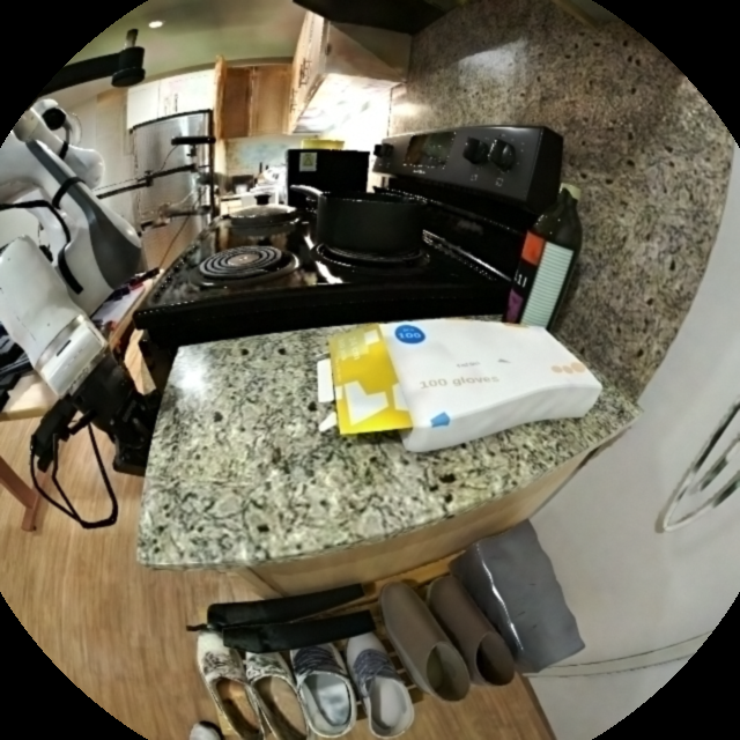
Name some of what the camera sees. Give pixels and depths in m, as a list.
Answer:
- stove burner coil (245,263): 0.419 m
- grey box (520,596): 0.326 m
- white trainer (330,671): 0.281 m
- black saucepan (363,224): 0.428 m
- stove knob (500,147): 0.357 m

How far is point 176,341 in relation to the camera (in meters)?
0.339

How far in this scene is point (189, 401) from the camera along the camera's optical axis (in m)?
0.272

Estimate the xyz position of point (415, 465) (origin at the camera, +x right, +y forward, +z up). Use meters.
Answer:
(0.039, 0.241, -0.081)

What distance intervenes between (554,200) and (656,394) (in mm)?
352

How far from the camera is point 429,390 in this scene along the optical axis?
25.1cm

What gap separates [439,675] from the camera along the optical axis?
1.008 feet

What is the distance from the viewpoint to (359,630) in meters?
0.338

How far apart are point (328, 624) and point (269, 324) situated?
464 mm

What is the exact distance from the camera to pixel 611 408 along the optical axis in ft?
1.027

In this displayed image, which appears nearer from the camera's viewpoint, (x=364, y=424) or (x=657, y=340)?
(x=364, y=424)

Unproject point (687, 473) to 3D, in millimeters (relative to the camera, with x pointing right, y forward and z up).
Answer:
(480, 243, -156)

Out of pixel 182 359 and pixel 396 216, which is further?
pixel 396 216

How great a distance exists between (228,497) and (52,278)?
28.6 centimetres

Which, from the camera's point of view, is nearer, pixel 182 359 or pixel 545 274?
pixel 182 359

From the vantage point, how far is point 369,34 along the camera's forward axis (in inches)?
21.60

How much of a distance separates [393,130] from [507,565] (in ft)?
4.553

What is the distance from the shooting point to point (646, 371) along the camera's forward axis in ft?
0.967
